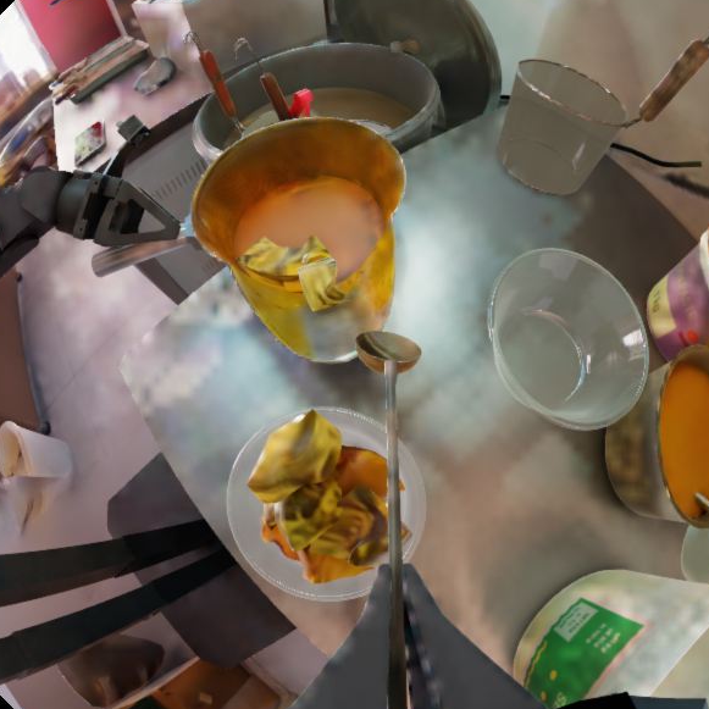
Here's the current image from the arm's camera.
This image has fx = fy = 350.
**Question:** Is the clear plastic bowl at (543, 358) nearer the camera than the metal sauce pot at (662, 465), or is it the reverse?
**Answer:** metal sauce pot

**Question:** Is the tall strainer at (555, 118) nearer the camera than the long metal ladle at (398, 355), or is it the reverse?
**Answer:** long metal ladle

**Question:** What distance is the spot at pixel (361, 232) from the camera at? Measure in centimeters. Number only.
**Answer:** 36.9

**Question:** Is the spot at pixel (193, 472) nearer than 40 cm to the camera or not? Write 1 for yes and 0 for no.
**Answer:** 1

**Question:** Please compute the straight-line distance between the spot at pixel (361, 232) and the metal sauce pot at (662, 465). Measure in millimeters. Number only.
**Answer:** 370

